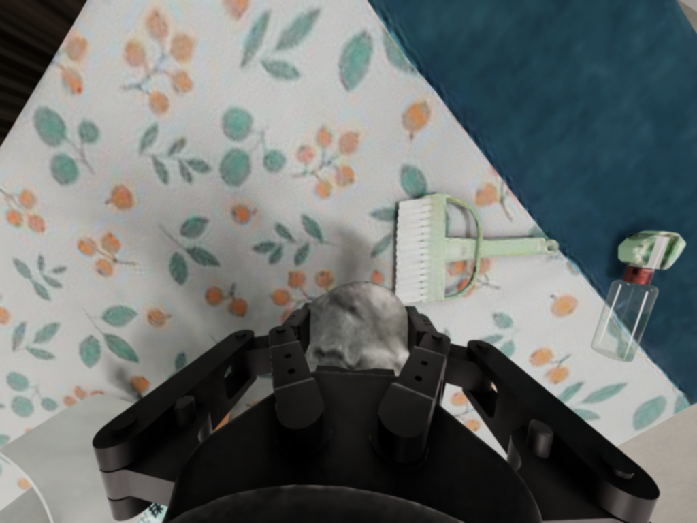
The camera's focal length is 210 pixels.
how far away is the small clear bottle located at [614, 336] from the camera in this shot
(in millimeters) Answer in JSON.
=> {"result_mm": 201}
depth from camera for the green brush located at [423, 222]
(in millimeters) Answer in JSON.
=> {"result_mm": 193}
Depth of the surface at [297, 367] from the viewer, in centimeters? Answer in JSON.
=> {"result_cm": 7.5}
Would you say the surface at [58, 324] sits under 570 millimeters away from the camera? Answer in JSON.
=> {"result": true}
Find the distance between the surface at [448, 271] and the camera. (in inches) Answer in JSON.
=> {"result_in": 8.6}
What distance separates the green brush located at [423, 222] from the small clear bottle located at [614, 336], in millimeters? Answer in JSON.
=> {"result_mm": 213}
